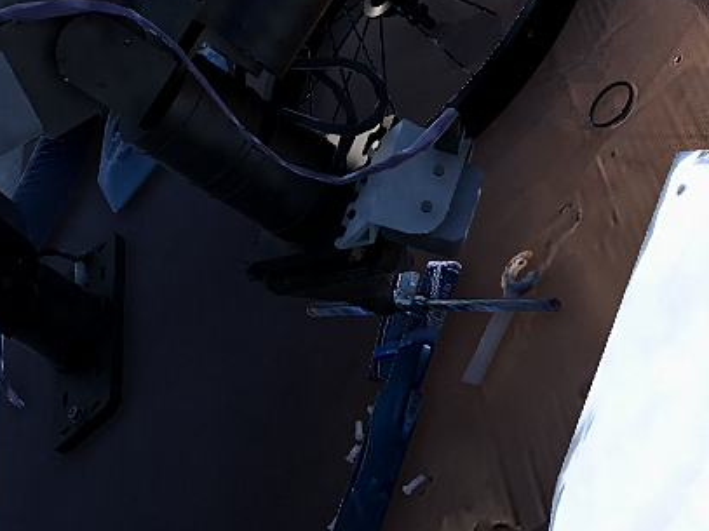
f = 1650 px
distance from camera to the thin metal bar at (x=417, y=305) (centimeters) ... 94.4
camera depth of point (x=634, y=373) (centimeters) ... 74.9
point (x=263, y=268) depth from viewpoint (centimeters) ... 87.8
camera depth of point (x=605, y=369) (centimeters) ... 77.5
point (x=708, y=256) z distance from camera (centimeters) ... 69.3
